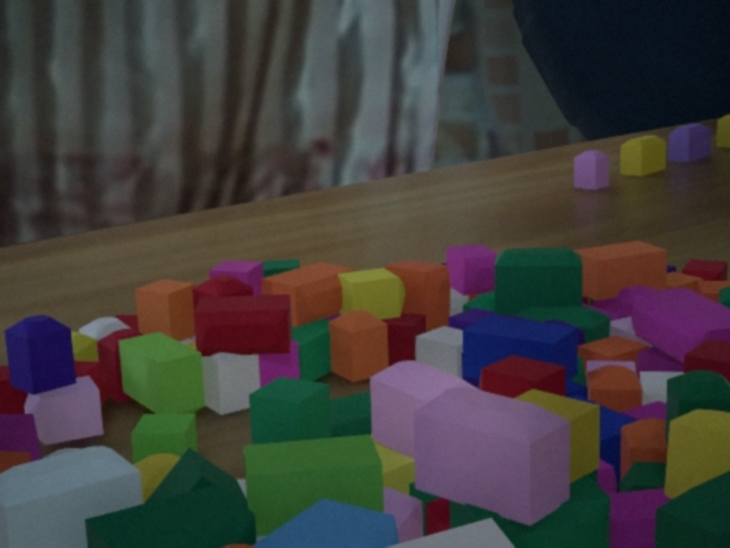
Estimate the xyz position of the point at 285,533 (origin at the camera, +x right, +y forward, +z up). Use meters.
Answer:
(-0.009, 0.137, -0.028)

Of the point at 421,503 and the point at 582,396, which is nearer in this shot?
the point at 421,503

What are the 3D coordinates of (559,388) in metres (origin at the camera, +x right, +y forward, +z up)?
(0.029, 0.186, -0.017)

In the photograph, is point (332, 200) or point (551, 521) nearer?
point (551, 521)

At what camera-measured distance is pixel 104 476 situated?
0.144 meters

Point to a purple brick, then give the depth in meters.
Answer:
[680,144], 0.442 meters

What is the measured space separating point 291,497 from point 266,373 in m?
0.072

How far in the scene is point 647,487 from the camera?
0.164 m

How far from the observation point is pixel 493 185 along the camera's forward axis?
0.416 m

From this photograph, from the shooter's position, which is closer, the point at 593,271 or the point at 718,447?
the point at 718,447

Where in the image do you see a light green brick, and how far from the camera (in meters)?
(180, 376), 0.212 meters

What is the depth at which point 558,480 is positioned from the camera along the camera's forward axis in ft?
0.460

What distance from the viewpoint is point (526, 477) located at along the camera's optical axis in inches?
5.35

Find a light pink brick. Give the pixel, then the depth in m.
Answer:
[500,463], 0.138 m

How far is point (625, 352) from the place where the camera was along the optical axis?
0.217 m

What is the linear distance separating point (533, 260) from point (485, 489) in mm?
98

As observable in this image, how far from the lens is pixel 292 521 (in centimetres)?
13.9

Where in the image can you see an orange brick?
(322, 291)

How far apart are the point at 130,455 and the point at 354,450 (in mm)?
62

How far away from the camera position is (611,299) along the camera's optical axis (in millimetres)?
244
